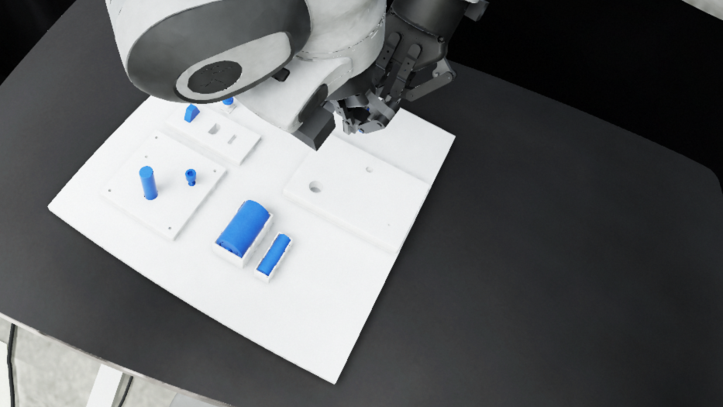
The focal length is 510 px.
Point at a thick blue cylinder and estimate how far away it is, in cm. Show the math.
Pixel: (244, 231)
Edge pixels: (227, 251), (261, 204)
Apparent size = sqrt((261 - 227)**2 + (251 - 204)**2) = 58 px
Physical size ~ 6.2 cm
Depth = focal length * physical size / apparent size = 510 * 6.2 / 58 = 54.5 cm
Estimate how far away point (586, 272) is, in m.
0.675
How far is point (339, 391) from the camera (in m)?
0.491
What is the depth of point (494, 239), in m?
0.655
